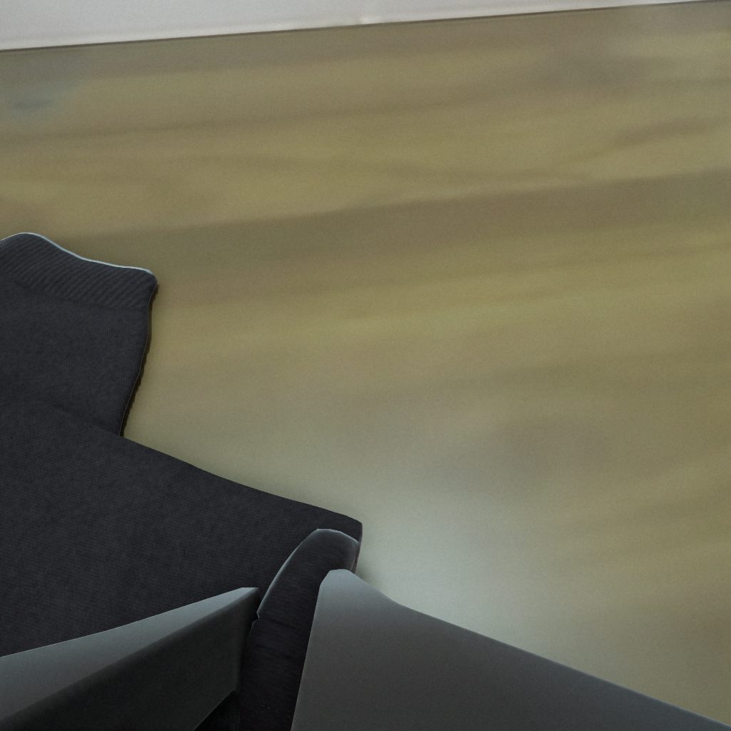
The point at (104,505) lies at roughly 10 cm from the camera.
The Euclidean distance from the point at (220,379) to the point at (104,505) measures 5 cm.
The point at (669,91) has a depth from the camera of 25 cm.
